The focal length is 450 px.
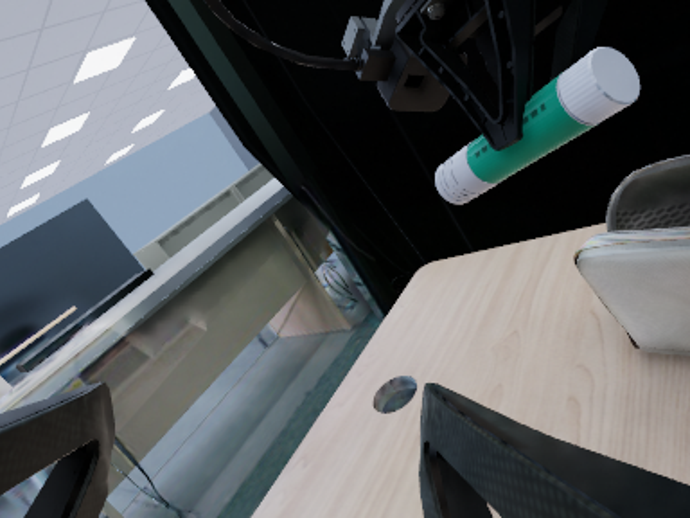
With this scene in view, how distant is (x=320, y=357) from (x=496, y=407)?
1.673 m

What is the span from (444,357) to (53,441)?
0.422 m

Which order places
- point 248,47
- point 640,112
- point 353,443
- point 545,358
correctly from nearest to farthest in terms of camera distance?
point 545,358 < point 353,443 < point 640,112 < point 248,47

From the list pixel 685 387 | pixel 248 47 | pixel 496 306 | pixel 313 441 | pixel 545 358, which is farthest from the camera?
pixel 248 47

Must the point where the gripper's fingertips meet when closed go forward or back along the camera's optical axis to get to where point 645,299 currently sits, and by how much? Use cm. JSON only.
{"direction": "forward", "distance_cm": 21.5}

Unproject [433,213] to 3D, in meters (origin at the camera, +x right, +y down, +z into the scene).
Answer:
(0.312, -0.163, 1.618)

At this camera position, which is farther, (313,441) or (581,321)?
(313,441)

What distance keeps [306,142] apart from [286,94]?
179 mm

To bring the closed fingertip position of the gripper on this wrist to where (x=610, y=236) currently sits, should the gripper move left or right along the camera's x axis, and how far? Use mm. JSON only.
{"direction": "right", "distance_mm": 183}

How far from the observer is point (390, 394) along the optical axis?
0.478 meters

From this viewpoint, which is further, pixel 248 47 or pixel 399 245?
pixel 399 245

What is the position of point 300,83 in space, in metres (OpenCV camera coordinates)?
(-0.148, -0.581, 1.471)

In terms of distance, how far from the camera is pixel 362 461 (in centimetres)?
39.5

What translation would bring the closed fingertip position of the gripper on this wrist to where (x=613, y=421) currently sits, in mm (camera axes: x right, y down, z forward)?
(191, 73, 215)

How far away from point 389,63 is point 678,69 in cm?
128.4

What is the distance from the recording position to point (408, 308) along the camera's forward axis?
0.582 metres

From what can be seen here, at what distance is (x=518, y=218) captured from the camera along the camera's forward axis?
1493mm

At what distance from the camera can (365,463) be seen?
391 mm

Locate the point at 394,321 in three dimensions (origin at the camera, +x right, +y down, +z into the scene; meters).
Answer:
(0.062, 0.079, 0.575)

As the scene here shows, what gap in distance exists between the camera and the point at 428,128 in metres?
1.424

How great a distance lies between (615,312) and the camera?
0.332m

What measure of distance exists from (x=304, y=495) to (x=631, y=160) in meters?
1.354

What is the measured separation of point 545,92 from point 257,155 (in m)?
1.649

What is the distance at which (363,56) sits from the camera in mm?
269

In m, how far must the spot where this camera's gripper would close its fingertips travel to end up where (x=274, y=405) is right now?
1.874

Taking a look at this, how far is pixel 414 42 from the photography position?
0.749 feet

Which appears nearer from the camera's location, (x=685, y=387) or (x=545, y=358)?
(x=685, y=387)
